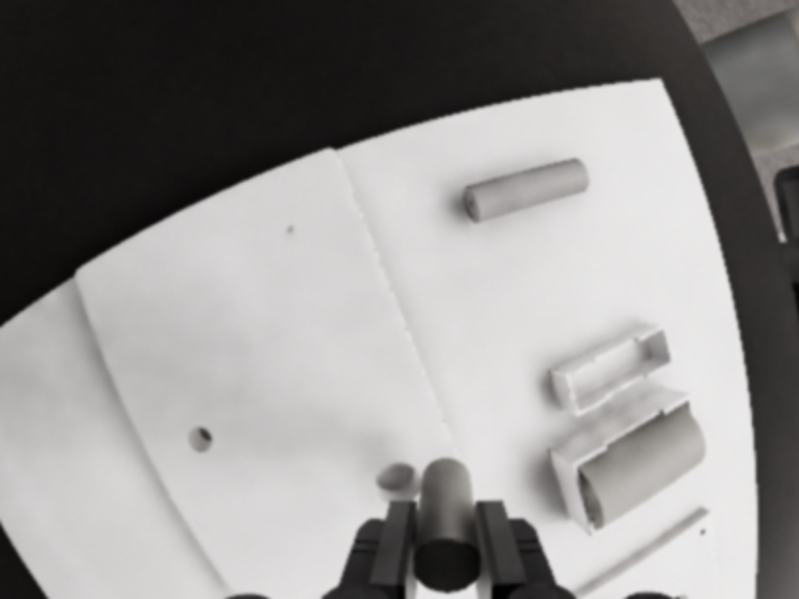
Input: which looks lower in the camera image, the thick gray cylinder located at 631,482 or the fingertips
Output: The fingertips
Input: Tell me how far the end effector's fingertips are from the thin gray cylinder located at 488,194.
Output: 11.6 cm
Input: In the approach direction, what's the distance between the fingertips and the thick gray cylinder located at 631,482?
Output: 5.4 cm
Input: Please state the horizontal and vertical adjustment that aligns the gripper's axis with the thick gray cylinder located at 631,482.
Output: Right: 7.3 cm, then down: 1.1 cm
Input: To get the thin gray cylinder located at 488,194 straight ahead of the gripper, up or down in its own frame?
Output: Up
